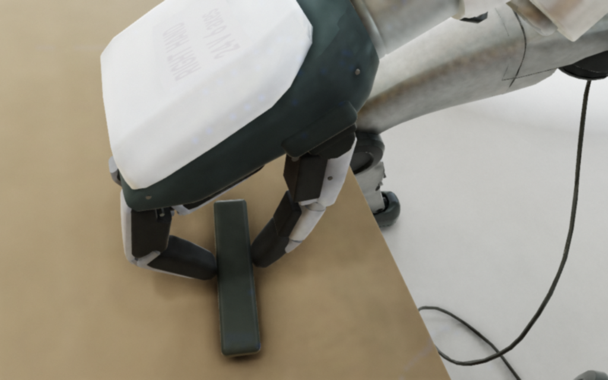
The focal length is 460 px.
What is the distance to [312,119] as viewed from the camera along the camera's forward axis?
0.179 meters

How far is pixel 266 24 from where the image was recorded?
16.1 cm

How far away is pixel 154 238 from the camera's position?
0.682ft

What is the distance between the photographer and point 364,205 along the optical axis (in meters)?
0.309

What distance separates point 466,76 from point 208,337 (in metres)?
0.347

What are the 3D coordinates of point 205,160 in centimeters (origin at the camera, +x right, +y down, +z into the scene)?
(-3.8, -1.2, 17.6)

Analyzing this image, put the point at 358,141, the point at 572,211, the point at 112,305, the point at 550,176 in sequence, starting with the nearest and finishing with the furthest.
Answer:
the point at 112,305, the point at 358,141, the point at 572,211, the point at 550,176

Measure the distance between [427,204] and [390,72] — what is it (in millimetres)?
503

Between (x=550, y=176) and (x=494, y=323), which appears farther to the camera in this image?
(x=550, y=176)

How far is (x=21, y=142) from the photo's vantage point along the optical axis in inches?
11.31

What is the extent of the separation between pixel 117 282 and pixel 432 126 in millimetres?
903

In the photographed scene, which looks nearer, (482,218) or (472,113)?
(482,218)

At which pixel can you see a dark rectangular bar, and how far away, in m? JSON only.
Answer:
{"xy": [239, 312], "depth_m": 0.239}

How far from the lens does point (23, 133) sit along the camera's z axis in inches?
11.45

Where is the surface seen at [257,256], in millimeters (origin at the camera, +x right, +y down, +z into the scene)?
(-25, 37, 252)

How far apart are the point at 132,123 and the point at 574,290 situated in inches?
36.48

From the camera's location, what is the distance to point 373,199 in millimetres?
751

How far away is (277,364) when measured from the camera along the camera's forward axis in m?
0.241
